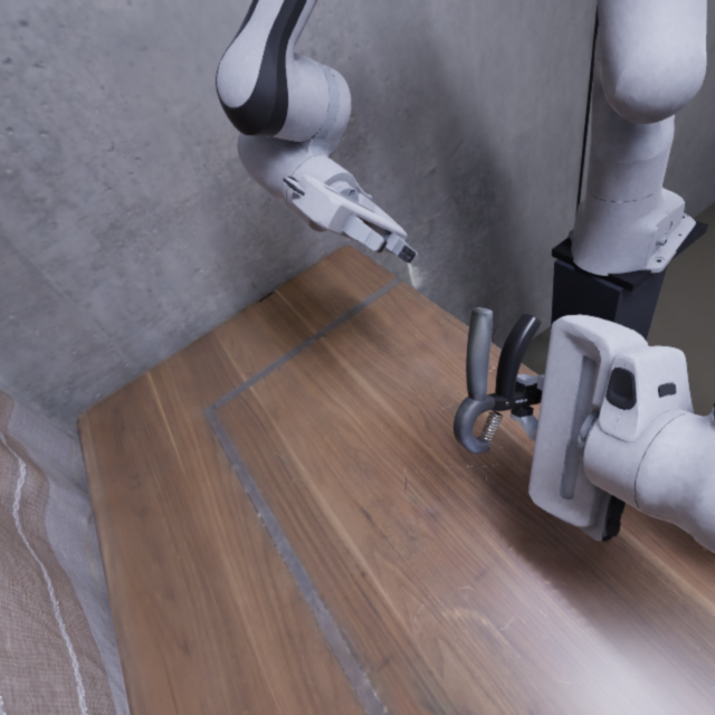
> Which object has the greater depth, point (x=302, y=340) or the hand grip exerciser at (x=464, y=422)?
point (x=302, y=340)
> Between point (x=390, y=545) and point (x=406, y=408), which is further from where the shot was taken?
point (x=406, y=408)
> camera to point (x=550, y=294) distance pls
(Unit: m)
1.749 m
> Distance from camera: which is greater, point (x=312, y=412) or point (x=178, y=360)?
point (x=178, y=360)
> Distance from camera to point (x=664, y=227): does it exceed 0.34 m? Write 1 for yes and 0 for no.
1
